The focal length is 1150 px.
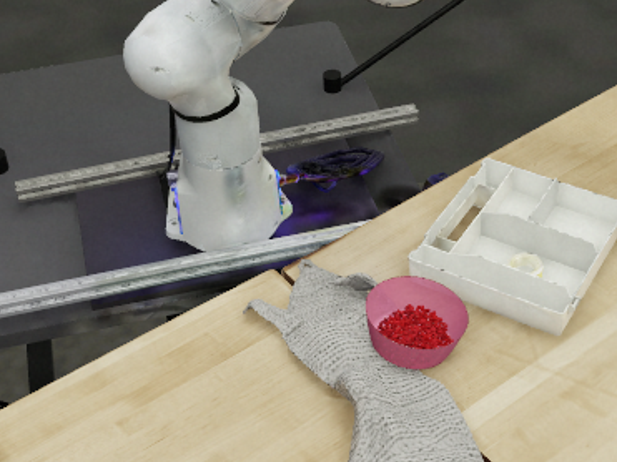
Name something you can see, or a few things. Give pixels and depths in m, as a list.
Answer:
- white box [526, 210]: 1.511 m
- grey cloth [393, 441]: 1.199 m
- pink bowl [439, 298]: 1.360 m

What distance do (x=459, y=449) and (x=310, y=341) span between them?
22.2 centimetres

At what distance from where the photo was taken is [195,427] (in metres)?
1.275

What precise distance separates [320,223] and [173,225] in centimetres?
21.5

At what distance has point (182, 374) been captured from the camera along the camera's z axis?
4.374ft

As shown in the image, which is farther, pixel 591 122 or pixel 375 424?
pixel 591 122

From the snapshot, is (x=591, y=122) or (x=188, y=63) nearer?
(x=188, y=63)

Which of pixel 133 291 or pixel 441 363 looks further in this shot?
pixel 133 291

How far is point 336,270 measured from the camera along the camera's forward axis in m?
1.449

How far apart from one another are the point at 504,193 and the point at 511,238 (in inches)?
3.51

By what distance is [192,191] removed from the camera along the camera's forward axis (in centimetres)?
160.2

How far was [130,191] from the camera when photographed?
1.795 m

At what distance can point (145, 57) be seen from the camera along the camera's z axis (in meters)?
1.375

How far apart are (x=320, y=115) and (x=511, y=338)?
70.8 cm

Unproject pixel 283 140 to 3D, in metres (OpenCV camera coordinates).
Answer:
(-0.040, -0.145, 1.840)

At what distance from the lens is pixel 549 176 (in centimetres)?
156.4

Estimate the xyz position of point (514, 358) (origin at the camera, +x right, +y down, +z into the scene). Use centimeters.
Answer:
(23.7, 14.6, 132.5)

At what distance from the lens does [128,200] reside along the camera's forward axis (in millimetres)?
1780
